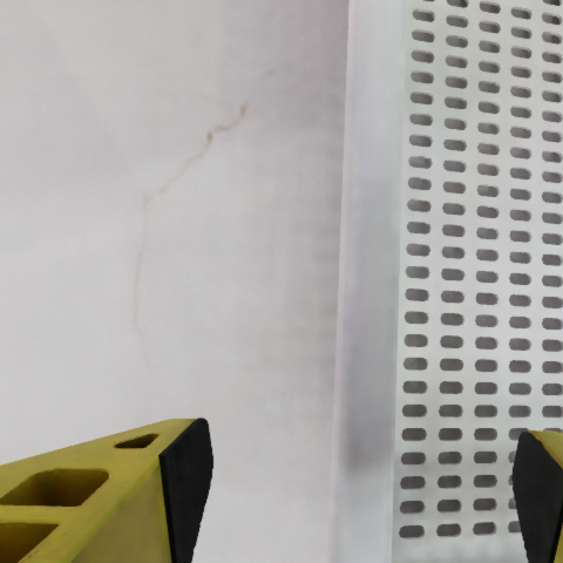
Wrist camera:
### how to center the jaws on the point at column 238, row 489? left or right, up or down, how much
Answer in a sentence.
Correction is 47 millimetres to the left and 94 millimetres down.

### Tell me the sideways offset of the point at column 66, row 205 relative to the end effector. Tell me briefly.
113 millimetres to the left, roughly.

### Along the approach axis only, how far from the fingertips to the point at column 253, row 408? Tell me briefly.
About 86 millimetres, forward only.

### How far is the point at column 66, row 205 in front of your fingers, counting only the gripper's forward direction? Tell me briefly.
The point at column 66, row 205: 113 millimetres.

### left or right to line up w/ the point at column 253, row 408? Tell me briefly.
Left, I think.

### Looking down the gripper's axis, how far ahead of the tips is the point at column 238, row 489? Tell me briefly.
68 millimetres ahead.

